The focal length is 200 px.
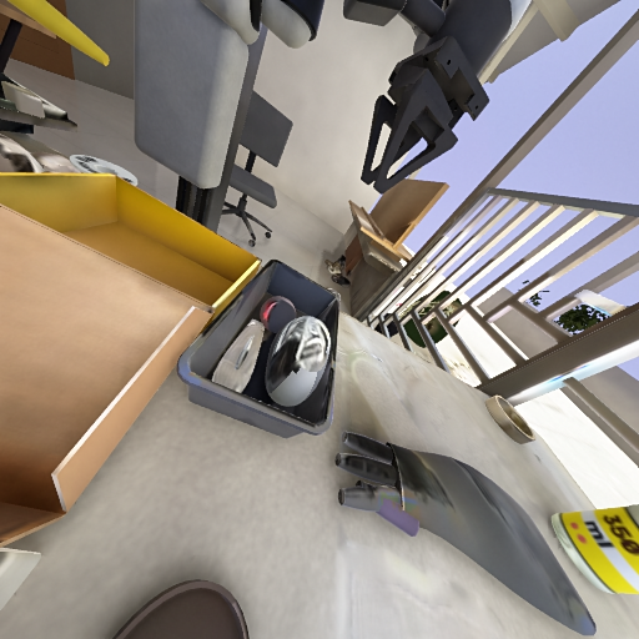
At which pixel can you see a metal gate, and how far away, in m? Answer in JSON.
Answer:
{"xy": [627, 224], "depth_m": 0.499}

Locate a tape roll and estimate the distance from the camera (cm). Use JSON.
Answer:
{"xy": [519, 431], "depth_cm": 39.4}

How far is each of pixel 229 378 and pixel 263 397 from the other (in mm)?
38

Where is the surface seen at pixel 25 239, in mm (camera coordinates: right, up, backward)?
(-189, 52, -128)

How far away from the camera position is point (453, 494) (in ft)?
0.66

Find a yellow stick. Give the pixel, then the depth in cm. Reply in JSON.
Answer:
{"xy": [66, 28], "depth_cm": 9.6}

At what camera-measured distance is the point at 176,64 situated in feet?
1.22

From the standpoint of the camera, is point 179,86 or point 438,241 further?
point 438,241

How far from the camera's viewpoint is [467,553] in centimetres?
17.8

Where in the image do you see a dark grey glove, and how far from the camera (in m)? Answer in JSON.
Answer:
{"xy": [416, 504], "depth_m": 0.177}

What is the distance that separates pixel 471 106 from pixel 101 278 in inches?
12.89

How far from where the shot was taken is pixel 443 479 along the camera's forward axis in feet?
0.68

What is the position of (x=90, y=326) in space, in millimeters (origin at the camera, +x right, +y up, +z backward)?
(-144, -4, -125)

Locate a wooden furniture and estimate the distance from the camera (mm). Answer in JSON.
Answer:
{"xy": [406, 202], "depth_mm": 1399}

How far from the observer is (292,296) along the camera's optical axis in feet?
1.00

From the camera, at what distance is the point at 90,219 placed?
21.3 cm

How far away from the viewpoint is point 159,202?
22.7 centimetres

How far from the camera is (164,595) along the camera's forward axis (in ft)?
0.29

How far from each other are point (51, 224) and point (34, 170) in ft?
0.21

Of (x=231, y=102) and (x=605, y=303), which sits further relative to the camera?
(x=605, y=303)

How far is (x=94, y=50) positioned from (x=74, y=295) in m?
0.13

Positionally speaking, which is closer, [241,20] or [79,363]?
[79,363]
